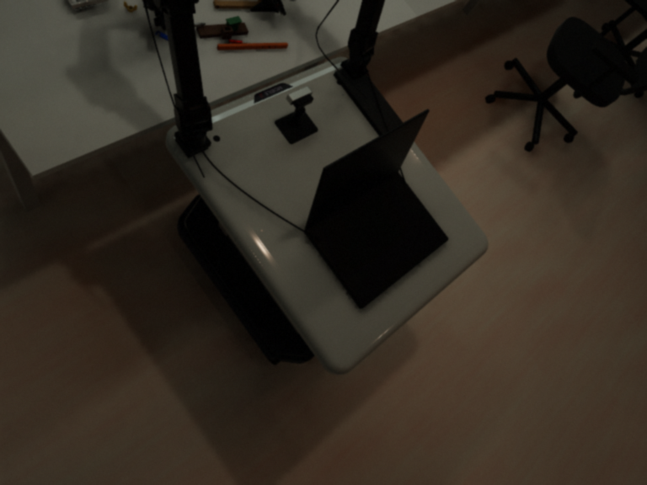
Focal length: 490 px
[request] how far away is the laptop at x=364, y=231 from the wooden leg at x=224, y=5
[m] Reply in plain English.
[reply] Around 0.81 metres, point to point.
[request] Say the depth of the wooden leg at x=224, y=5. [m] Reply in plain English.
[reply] Maybe 1.48 metres.
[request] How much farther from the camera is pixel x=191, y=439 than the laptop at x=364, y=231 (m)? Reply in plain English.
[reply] It's 0.36 metres deeper.
